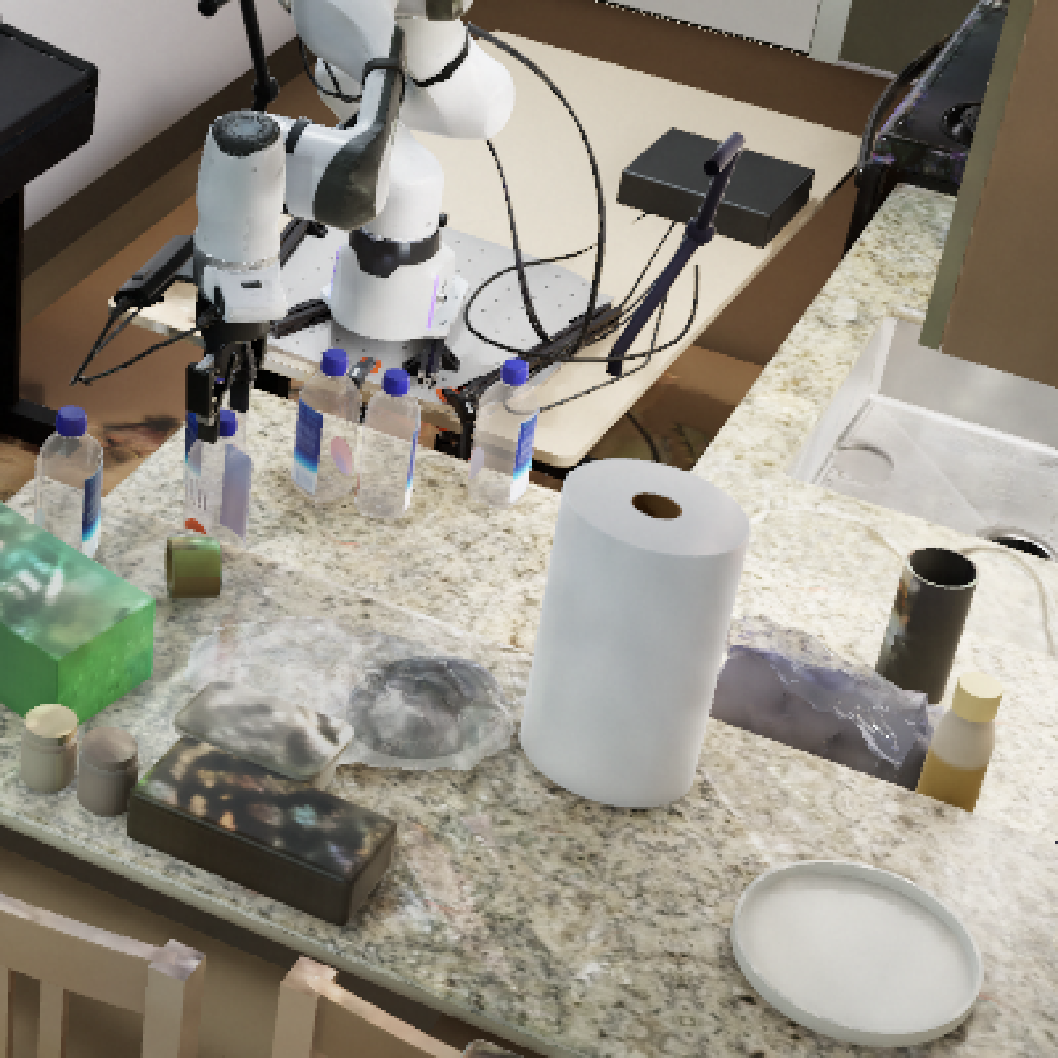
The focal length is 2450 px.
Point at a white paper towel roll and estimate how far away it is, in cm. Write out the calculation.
Pixel: (638, 673)
Endpoints: (598, 800), (665, 465)
Size in the image = sqrt((665 - 598)**2 + (800 - 465)**2) = 342 px
Actual size ~ 31.3 cm
Distance = focal length * actual size / size in the image = 2450 * 31.3 / 342 = 224.2 cm
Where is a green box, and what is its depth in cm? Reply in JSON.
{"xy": [78, 644], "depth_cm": 223.5}
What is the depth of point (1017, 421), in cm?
333.5
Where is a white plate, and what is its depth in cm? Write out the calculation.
Pixel: (874, 977)
Endpoints: (735, 913), (978, 993)
Size in the image = sqrt((978 - 735)**2 + (993 - 913)**2) = 256 px
Actual size ~ 20.9 cm
Distance = focal length * actual size / size in the image = 2450 * 20.9 / 256 = 200.0 cm
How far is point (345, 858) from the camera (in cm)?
207.2
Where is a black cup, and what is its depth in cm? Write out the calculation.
Pixel: (929, 625)
Endpoints: (891, 611), (962, 633)
Size in the image = sqrt((962 - 891)**2 + (633 - 611)**2) = 74 px
Actual size ~ 7.3 cm
Distance = focal length * actual size / size in the image = 2450 * 7.3 / 74 = 241.7 cm
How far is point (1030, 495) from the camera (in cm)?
324.4
